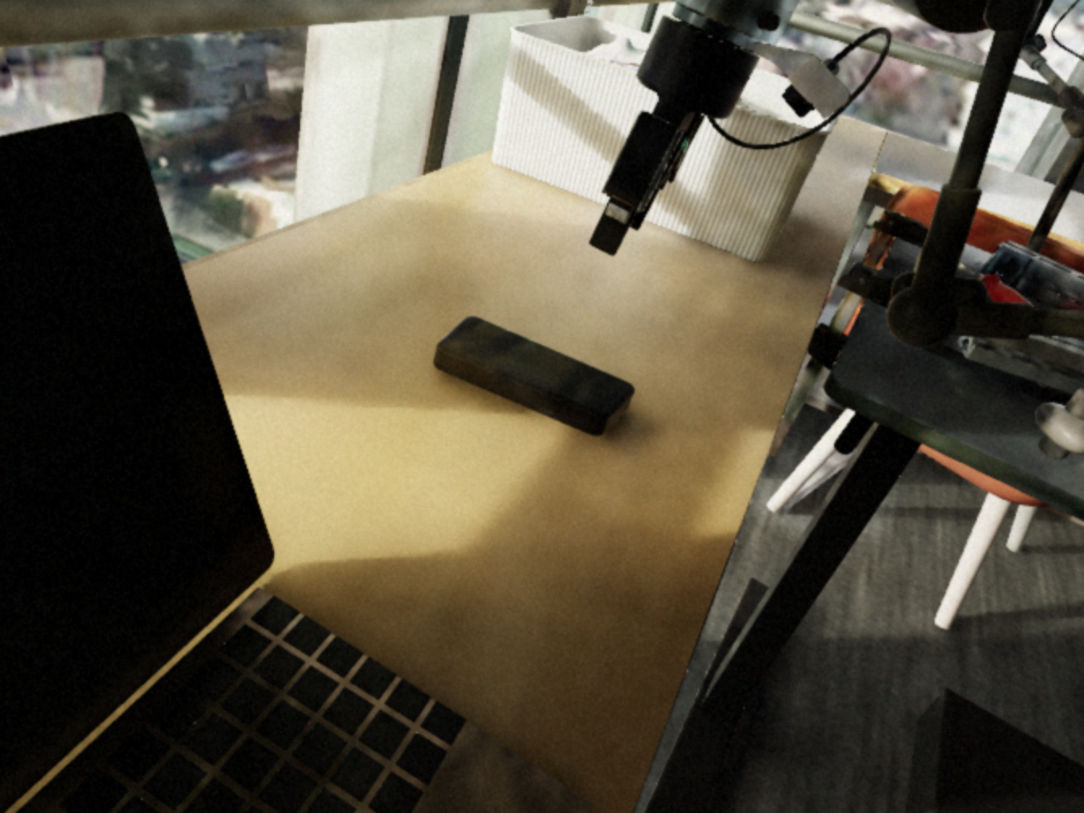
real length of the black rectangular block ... 5.5 in
